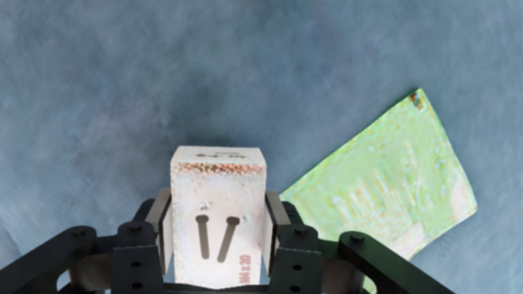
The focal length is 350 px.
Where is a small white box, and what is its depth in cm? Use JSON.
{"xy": [209, 192], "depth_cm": 13.4}
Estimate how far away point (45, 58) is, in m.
0.163
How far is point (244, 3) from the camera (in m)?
0.155
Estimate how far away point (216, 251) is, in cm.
14.2
